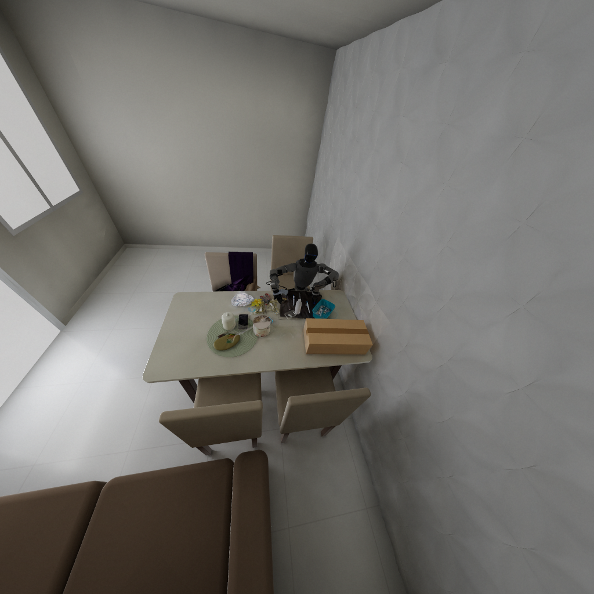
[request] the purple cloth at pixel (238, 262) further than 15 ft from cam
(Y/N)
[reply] N
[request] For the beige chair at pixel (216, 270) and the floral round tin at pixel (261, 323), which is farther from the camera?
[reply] the beige chair
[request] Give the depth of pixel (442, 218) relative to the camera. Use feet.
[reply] about 3.3 ft
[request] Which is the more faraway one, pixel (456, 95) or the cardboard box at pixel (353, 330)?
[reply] the cardboard box at pixel (353, 330)
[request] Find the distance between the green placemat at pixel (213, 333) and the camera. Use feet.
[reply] about 5.0 ft
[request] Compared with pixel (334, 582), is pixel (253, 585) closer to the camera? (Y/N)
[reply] Y
